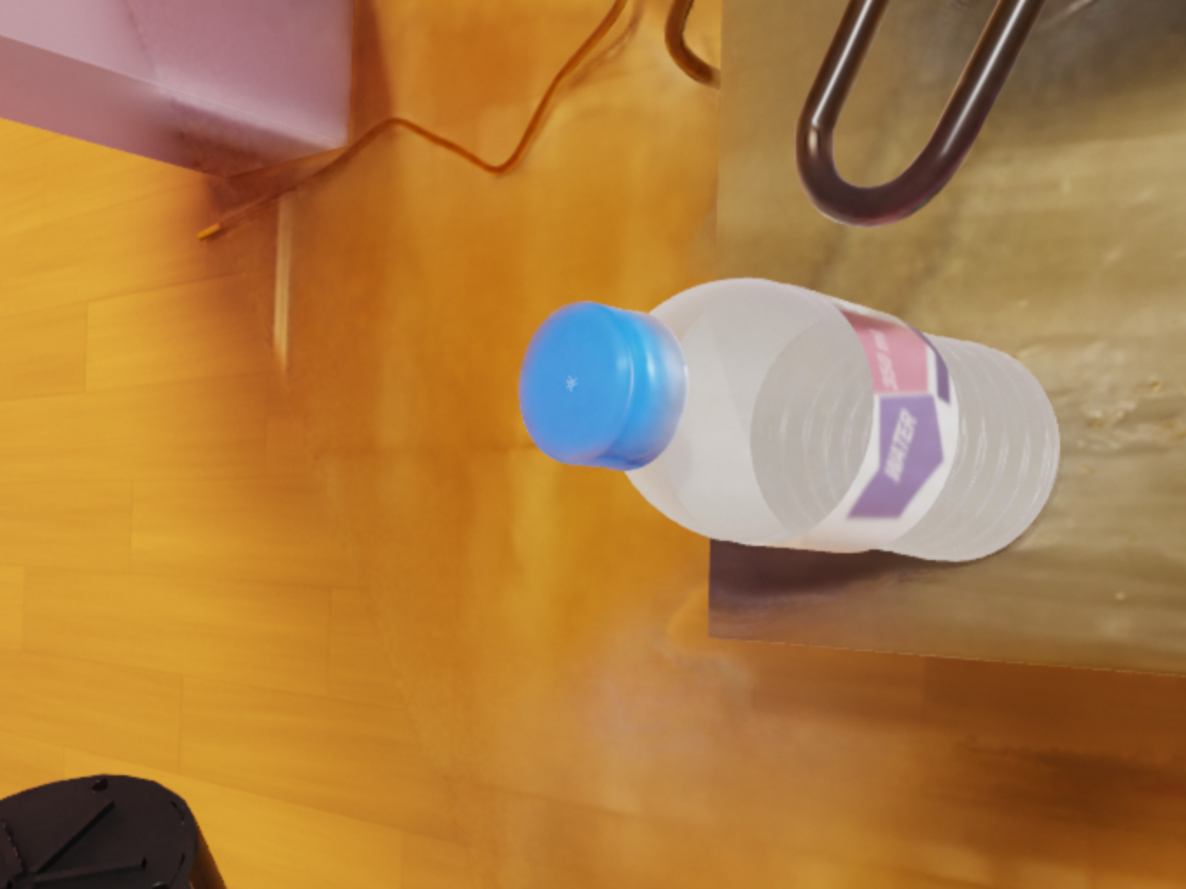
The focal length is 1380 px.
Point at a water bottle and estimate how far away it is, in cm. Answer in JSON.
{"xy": [819, 410], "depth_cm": 29.6}
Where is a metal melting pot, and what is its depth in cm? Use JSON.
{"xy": [1020, 23], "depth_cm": 23.1}
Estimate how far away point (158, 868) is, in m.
0.26
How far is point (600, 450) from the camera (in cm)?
27.5
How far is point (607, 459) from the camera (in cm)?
27.9
